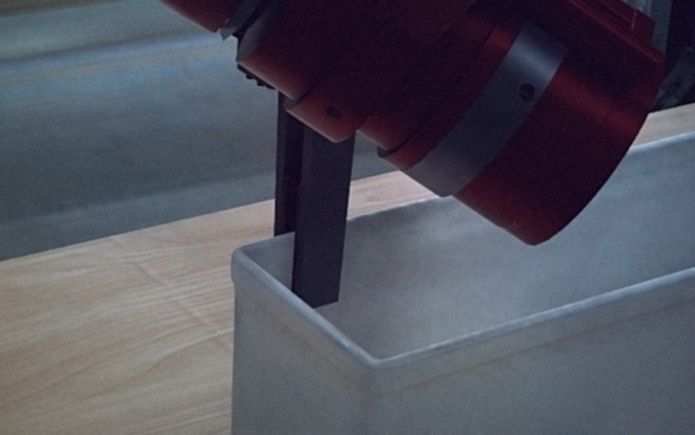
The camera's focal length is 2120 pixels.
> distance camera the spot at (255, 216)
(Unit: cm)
116
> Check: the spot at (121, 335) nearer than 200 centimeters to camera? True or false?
True
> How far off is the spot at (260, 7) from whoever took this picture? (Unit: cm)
53
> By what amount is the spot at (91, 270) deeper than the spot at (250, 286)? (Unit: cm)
26
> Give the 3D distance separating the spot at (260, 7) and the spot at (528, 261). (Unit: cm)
44
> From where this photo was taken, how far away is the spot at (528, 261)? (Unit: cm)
95
